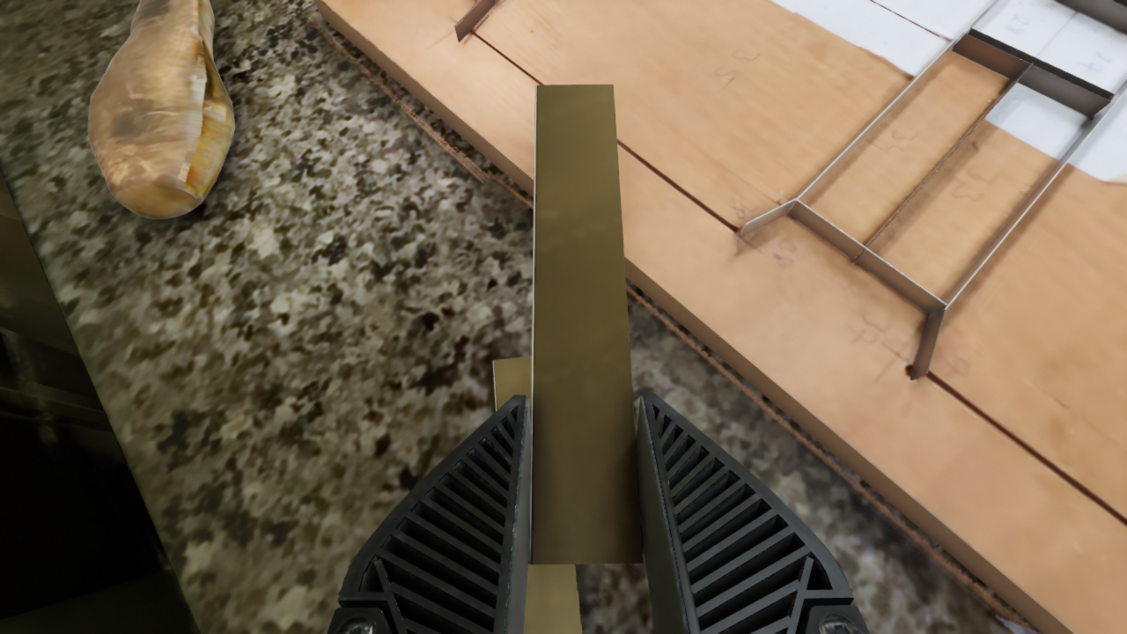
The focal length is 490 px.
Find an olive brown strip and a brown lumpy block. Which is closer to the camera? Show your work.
Olive brown strip: at (582, 350), depth ≈ 11.9 cm
Brown lumpy block: at (154, 123), depth ≈ 21.2 cm
Depths: 11.9 < 21.2
Closer: olive brown strip
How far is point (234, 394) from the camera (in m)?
0.196
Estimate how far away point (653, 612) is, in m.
0.092
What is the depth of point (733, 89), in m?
0.229
